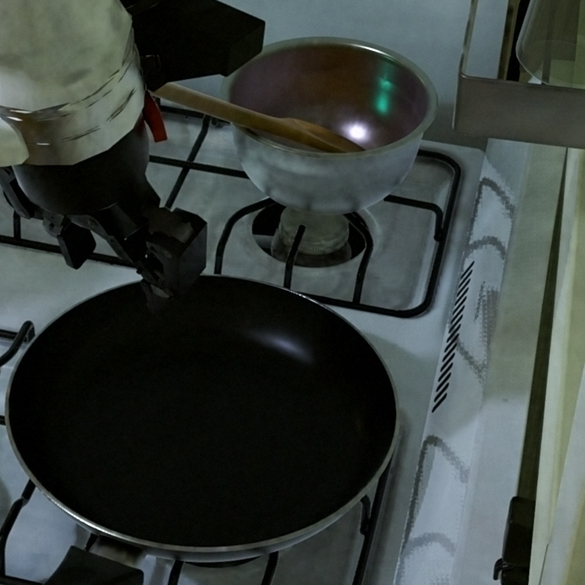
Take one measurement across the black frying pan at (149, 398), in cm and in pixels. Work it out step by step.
Real span ≈ 26.3 cm
Edge pixels: (18, 460), (391, 374)
Span in pixels = √((391 − 18)² + (460 − 374)²) = 383 px
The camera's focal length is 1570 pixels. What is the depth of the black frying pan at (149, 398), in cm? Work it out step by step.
Distance from the camera = focal length × real span ÷ span in pixels = 1570 × 26.3 ÷ 383 = 107.8 cm
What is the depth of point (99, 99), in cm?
76.1
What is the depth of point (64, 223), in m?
0.92
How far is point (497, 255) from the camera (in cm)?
116.8
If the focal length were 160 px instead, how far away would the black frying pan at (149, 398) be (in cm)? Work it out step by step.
Distance from the camera = focal length × real span ÷ span in pixels = 160 × 26.3 ÷ 383 = 11.0 cm
